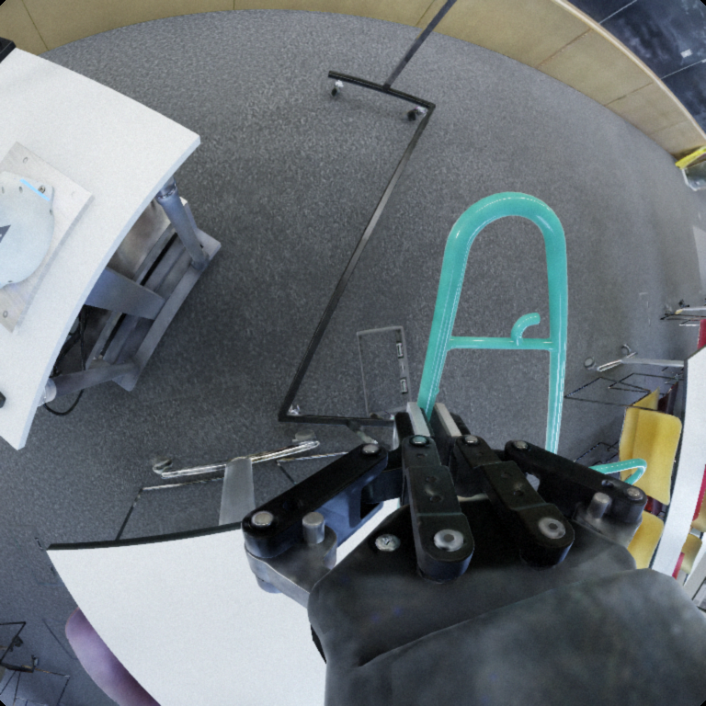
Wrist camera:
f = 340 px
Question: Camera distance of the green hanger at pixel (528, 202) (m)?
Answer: 0.092m

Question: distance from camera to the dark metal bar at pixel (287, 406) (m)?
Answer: 1.083m

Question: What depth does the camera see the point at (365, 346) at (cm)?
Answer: 132.0cm

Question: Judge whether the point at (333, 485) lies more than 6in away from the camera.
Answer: no

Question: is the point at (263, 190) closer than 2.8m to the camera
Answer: yes

